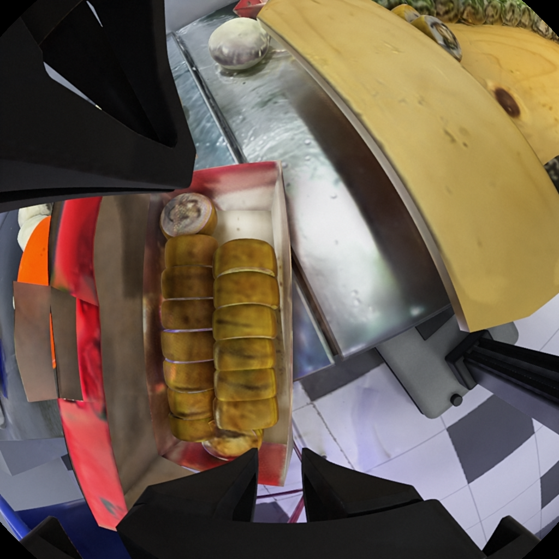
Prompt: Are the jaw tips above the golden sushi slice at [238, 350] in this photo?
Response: No.

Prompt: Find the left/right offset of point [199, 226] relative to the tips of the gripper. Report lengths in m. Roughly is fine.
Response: Something like 0.06 meters left.

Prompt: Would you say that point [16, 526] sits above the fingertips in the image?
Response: No.

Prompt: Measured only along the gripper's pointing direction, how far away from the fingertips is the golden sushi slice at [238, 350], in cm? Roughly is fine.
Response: Approximately 4 centimeters.

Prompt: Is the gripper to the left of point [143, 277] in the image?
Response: No.

